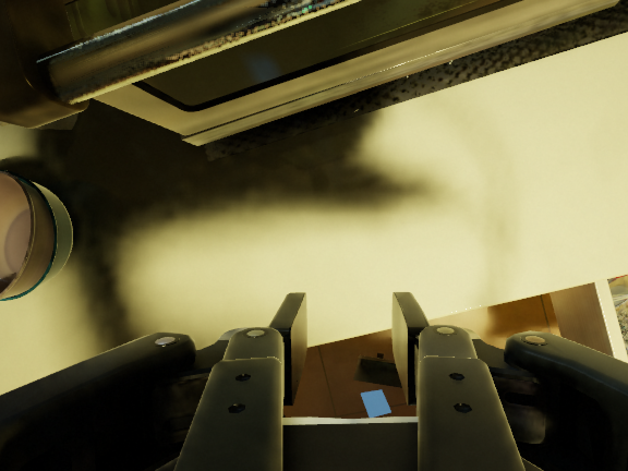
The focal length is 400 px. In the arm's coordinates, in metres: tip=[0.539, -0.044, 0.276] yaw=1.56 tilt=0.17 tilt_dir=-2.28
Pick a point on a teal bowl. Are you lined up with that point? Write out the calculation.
Teal bowl: at (53, 208)
Spot straight below the gripper: (383, 262)
Gap right in the picture: about -0.292 m
Gap up in the picture: about 0.047 m
Picture right, in the arm's axes = (cos(yaw), sin(yaw)) = (cos(1.56), sin(1.56)) = (0.011, 1.000)
Picture up, in the arm's axes = (-sin(yaw), cos(yaw)) = (-1.000, 0.011)
Move = gap right * picture right + gap up * picture up = -0.292 * (0.011, 1.000) + 0.047 * (-1.000, 0.011) = (-0.050, -0.291) m
Goal = tip + move = (0.539, -0.044) + (-0.050, -0.291) = (0.489, -0.335) m
Length of the move = sqrt((-0.050)^2 + (-0.291)^2) = 0.295 m
Lined up (within 0.02 m)? 0.295 >= 0.02, so no
